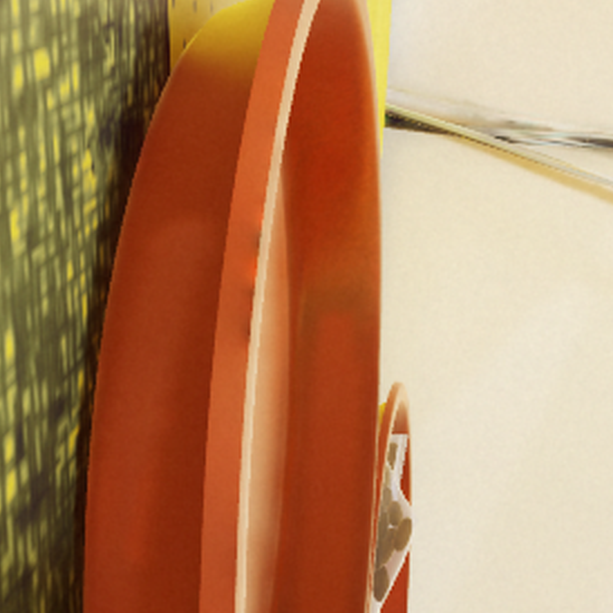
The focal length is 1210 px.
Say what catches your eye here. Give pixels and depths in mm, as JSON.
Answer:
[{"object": "filled bag", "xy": [397, 547], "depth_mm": 468}, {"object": "orange plate", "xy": [231, 540], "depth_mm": 177}]

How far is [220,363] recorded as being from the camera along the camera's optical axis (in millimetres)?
179

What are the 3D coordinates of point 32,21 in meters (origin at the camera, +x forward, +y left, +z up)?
(0.170, 0.039, 0.041)

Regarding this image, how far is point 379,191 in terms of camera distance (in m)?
0.384

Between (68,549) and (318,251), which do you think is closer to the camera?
(68,549)

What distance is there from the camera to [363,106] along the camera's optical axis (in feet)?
1.172

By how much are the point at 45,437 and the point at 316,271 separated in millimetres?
220

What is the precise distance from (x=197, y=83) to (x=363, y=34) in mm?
113

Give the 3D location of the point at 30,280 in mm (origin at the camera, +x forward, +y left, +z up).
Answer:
(174, 41, 4)

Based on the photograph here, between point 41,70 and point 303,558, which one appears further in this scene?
point 303,558

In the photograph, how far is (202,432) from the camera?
18.6 cm

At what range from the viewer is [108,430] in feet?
0.637

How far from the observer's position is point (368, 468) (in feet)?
1.353

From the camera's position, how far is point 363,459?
1.353 ft

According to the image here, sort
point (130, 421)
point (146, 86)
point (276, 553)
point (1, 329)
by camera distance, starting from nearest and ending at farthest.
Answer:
point (1, 329) → point (130, 421) → point (146, 86) → point (276, 553)

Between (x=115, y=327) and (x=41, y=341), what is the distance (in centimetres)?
2.1

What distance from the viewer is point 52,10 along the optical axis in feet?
0.584

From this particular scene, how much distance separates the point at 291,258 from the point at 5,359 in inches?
8.93
